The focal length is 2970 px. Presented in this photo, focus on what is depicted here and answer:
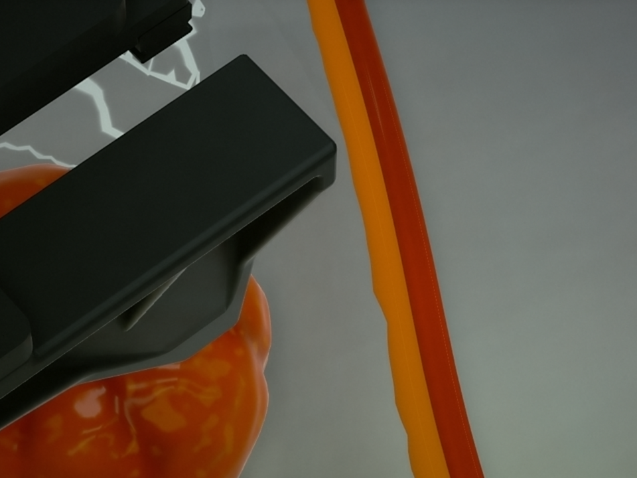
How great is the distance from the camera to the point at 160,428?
0.520 meters

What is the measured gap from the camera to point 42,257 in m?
0.394

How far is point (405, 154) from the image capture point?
1.840 feet

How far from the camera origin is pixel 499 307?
0.590 metres

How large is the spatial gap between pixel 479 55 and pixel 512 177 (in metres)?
0.031

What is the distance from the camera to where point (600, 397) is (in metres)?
0.579

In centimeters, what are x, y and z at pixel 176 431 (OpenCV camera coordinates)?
(-2.5, 3.4, 52.0)

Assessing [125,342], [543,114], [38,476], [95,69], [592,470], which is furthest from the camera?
[543,114]

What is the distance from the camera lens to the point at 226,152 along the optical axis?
15.89 inches

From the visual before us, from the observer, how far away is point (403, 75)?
619mm

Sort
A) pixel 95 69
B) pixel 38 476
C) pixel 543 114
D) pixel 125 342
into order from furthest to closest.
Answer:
1. pixel 543 114
2. pixel 38 476
3. pixel 125 342
4. pixel 95 69

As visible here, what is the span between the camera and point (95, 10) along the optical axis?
0.387 m

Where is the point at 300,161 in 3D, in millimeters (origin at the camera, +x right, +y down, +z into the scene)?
(-2, -10, 403)

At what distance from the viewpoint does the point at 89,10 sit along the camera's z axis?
387 millimetres

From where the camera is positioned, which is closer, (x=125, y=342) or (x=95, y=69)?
(x=95, y=69)

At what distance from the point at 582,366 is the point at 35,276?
0.211 m

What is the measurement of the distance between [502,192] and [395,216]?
0.190 feet

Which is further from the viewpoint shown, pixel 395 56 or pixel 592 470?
pixel 395 56

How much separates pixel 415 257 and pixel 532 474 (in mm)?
53

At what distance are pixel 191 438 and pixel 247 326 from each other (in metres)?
0.025

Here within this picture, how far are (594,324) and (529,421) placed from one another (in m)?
0.026

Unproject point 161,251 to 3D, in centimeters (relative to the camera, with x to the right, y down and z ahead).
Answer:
(-2.1, 0.2, 39.5)

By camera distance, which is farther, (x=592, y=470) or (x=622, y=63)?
(x=622, y=63)
